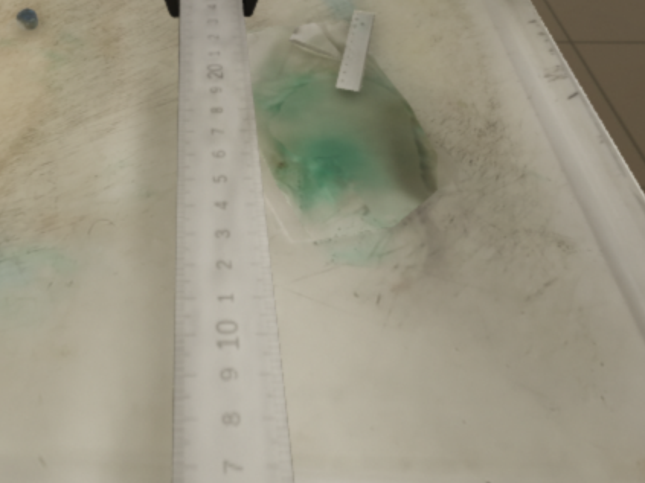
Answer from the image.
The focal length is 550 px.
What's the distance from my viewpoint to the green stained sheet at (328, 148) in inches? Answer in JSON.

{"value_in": 11.2}

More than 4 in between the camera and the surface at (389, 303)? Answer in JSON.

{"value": true}

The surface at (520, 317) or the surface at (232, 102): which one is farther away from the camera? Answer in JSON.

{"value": "surface at (520, 317)"}

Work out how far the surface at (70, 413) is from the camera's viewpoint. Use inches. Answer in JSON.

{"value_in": 7.3}

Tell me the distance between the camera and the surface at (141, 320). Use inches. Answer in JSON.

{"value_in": 8.3}

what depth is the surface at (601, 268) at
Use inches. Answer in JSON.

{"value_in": 10.6}

